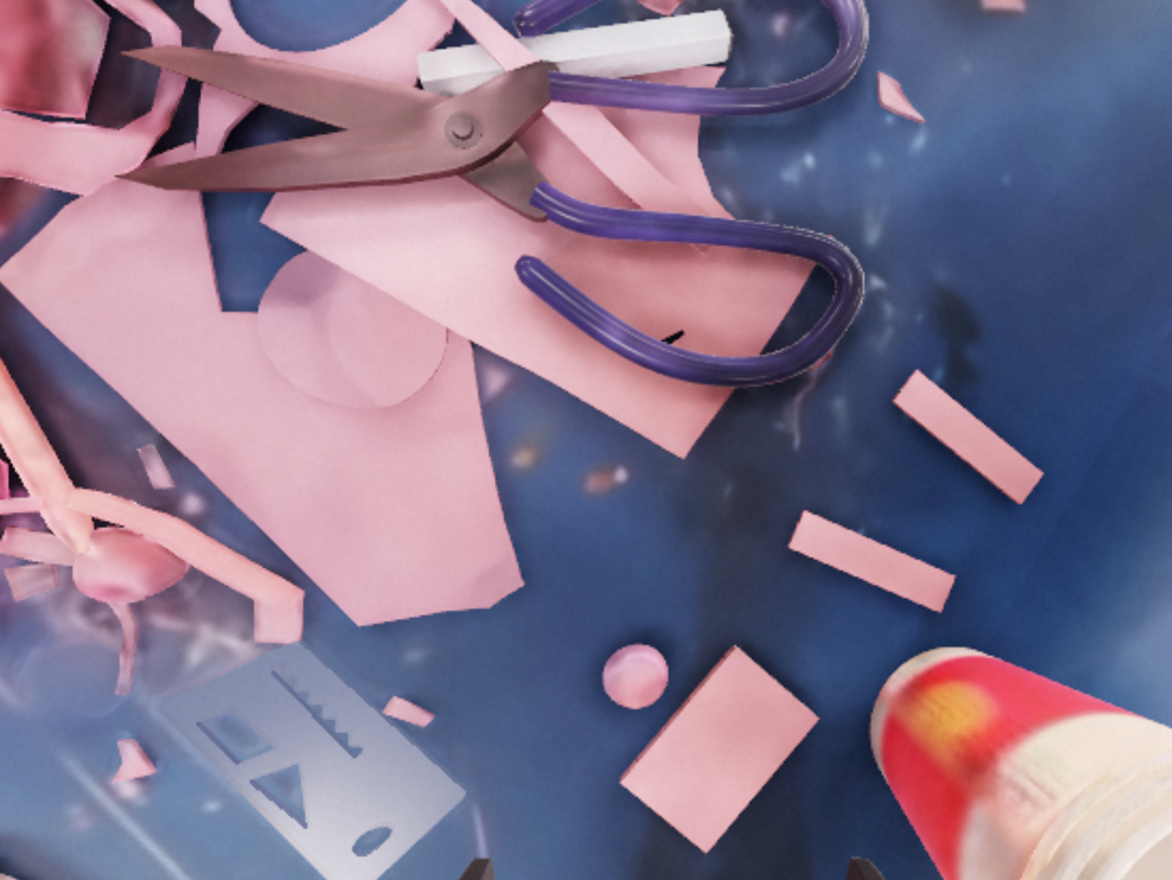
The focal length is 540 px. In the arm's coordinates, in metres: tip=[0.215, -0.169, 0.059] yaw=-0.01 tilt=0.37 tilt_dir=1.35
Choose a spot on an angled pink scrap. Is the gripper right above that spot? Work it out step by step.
Angled pink scrap: at (280, 618)
Where the gripper would land: (646, 703)
Offset right in the image ≈ -0.105 m
Offset up in the image ≈ 0.029 m
Image right, in the arm's axes = (cos(yaw), sin(yaw)) = (cos(-0.01), sin(-0.01)) = (1.000, -0.010)
Image up, in the arm's axes = (-sin(yaw), cos(yaw)) = (0.010, 1.000)
Move = offset right · image right + offset up · image up = -0.105 · (1.000, -0.010) + 0.029 · (0.010, 1.000) = (-0.105, 0.030) m
Goal = tip + move = (0.215, -0.169) + (-0.105, 0.030) = (0.110, -0.139) m
Distance to move = √((-0.105)² + 0.030²) = 0.109 m
Lined up (within 0.02 m)? 0.109 ≥ 0.02, so no
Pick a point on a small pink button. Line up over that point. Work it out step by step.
Small pink button: at (632, 673)
Where the gripper would land: (646, 703)
Offset right in the image ≈ -0.004 m
Offset up in the image ≈ 0.012 m
Image right, in the arm's axes = (cos(yaw), sin(yaw)) = (cos(-0.01), sin(-0.01)) = (1.000, -0.010)
Image up, in the arm's axes = (-sin(yaw), cos(yaw)) = (0.010, 1.000)
Move = offset right · image right + offset up · image up = -0.004 · (1.000, -0.010) + 0.012 · (0.010, 1.000) = (-0.004, 0.012) m
Goal = tip + move = (0.215, -0.169) + (-0.004, 0.012) = (0.211, -0.157) m
Distance to move = √((-0.004)² + 0.012²) = 0.013 m
Lined up before moving (within 0.02 m)? 0.013 < 0.02, so yes
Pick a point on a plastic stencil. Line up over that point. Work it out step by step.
Plastic stencil: at (368, 782)
Where the gripper would land: (646, 703)
Offset right in the image ≈ -0.082 m
Offset up in the image ≈ -0.020 m
Image right, in the arm's axes = (cos(yaw), sin(yaw)) = (cos(-0.01), sin(-0.01)) = (1.000, -0.010)
Image up, in the arm's axes = (-sin(yaw), cos(yaw)) = (0.010, 1.000)
Move = offset right · image right + offset up · image up = -0.082 · (1.000, -0.010) + (-0.020) · (0.010, 1.000) = (-0.082, -0.019) m
Goal = tip + move = (0.215, -0.169) + (-0.082, -0.019) = (0.133, -0.188) m
Distance to move = √((-0.082)² + (-0.019)²) = 0.084 m
Lined up before moving (within 0.02 m)? 0.084 ≥ 0.02, so no
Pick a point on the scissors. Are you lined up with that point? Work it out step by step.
Scissors: at (374, 154)
Where the gripper would land: (646, 703)
Offset right in the image ≈ -0.075 m
Offset up in the image ≈ 0.157 m
Image right, in the arm's axes = (cos(yaw), sin(yaw)) = (cos(-0.01), sin(-0.01)) = (1.000, -0.010)
Image up, in the arm's axes = (-sin(yaw), cos(yaw)) = (0.010, 1.000)
Move = offset right · image right + offset up · image up = -0.075 · (1.000, -0.010) + 0.157 · (0.010, 1.000) = (-0.073, 0.158) m
Goal = tip + move = (0.215, -0.169) + (-0.073, 0.158) = (0.142, -0.011) m
Distance to move = √((-0.073)² + 0.158²) = 0.174 m
Lined up (within 0.02 m)? 0.174 ≥ 0.02, so no
